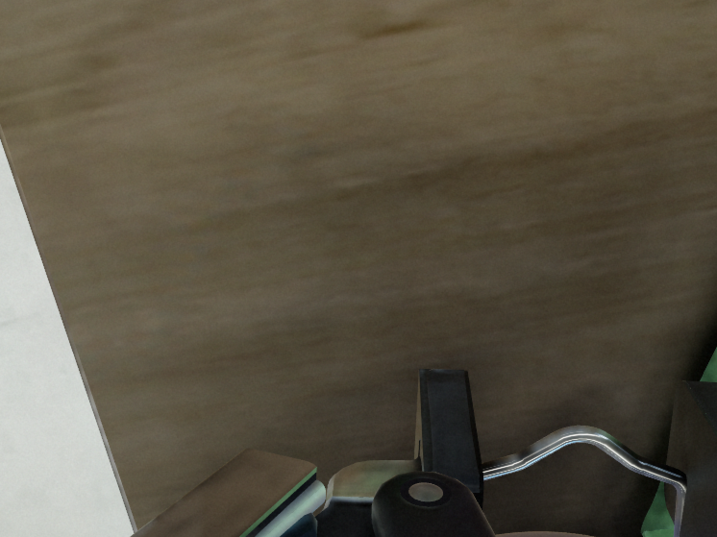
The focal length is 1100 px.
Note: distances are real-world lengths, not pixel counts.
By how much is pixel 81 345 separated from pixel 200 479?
0.112ft

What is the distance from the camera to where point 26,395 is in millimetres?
984

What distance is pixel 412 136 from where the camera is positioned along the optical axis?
0.607 ft

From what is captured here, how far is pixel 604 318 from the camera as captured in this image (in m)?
0.194

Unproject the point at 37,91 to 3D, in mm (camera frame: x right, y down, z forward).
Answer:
(-54, -30, 185)

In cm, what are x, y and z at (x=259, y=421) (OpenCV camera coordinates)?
(-1.8, 2.8, 20.3)

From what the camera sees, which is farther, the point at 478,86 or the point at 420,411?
the point at 478,86

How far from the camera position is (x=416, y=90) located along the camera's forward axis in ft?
0.599

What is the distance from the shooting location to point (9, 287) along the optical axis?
0.952m

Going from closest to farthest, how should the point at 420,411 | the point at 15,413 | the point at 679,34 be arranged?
1. the point at 420,411
2. the point at 679,34
3. the point at 15,413

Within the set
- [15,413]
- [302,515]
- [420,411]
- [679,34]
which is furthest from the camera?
[15,413]

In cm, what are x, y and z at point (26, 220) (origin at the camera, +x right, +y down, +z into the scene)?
(-28.3, -4.1, 93.3)

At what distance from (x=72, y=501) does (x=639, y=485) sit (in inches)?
35.11

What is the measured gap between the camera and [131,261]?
19.4cm

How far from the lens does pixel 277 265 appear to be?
0.633 feet

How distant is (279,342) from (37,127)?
0.056m

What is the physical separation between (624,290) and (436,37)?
55mm

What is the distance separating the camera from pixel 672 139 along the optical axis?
18.3cm

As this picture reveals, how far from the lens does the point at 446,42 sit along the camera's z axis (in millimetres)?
180

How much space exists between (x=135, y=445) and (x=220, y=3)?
3.26 inches

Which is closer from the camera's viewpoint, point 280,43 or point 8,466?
point 280,43

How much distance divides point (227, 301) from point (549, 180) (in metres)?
0.060

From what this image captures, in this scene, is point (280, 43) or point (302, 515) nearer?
point (302, 515)
